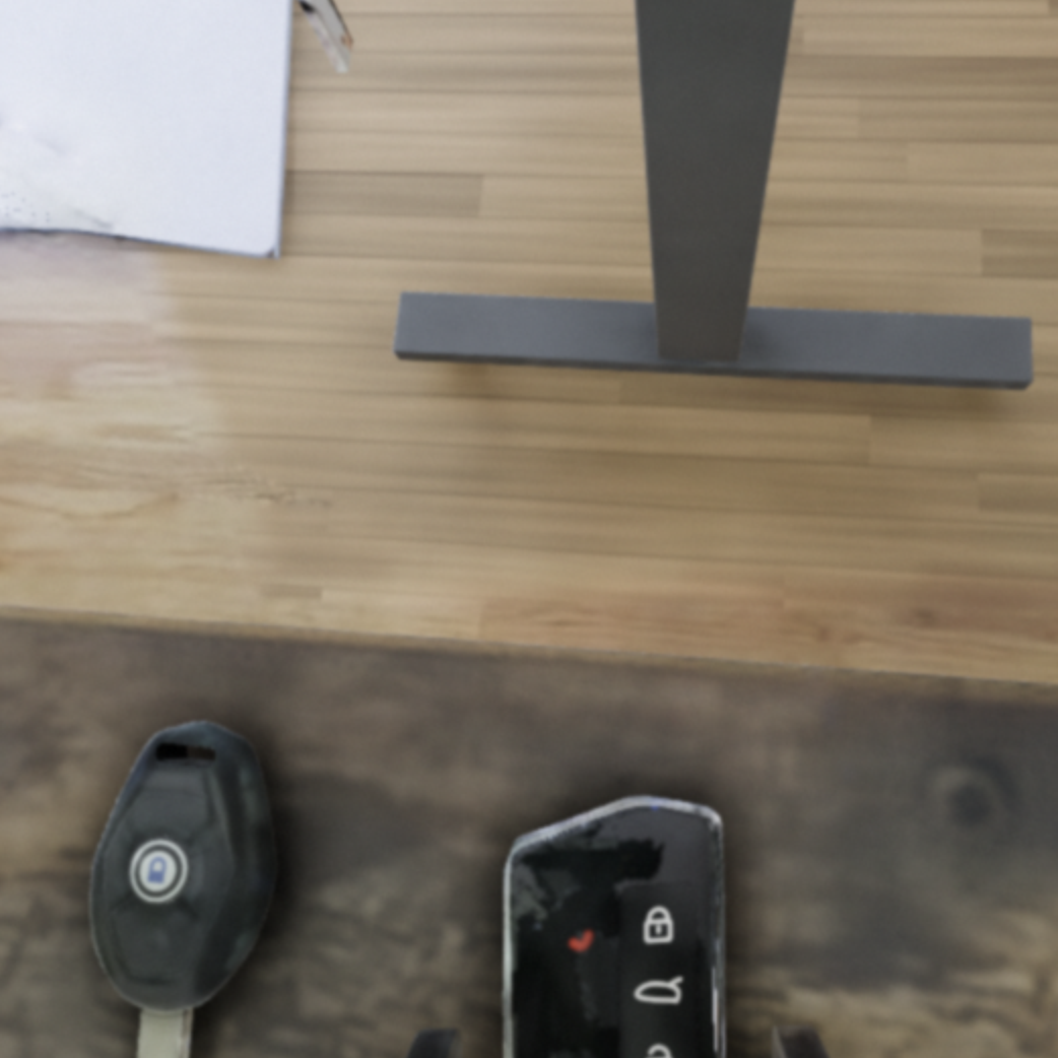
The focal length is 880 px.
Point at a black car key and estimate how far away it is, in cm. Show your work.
Pixel: (165, 929)
Edge pixels: (91, 934), (229, 979)
Span in the image = sqrt((229 - 91)**2 + (979 - 934)**2) = 145 px
Actual span ~ 2.6 cm
Depth = focal length * actual span / span in the image = 880 * 2.6 / 145 = 15.8 cm
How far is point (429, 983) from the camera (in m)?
0.158
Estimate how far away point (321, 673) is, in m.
0.172
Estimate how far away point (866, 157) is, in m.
1.025
